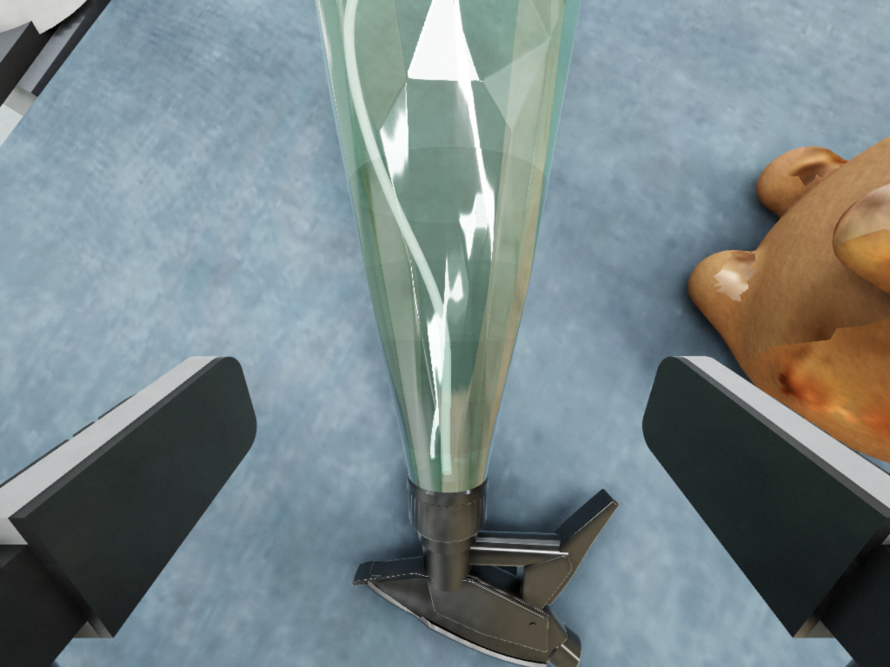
The gap between the jaw tips and the green spray bottle located at (x=412, y=79) is about eight centimetres.
In the end effector's own frame, reaching the spot at (x=228, y=606) takes a move of ten centimetres to the left, thirteen centimetres down and two centimetres forward.
The spot at (x=157, y=308) is positioned to the gripper's left.
With respect to the fingers, the spot at (x=269, y=174) is located on the left.
The estimated depth of the spot at (x=157, y=308) from the camera is sixteen centimetres.
To line the gripper up with the spot at (x=269, y=174) in its own frame, it must move four centimetres up.
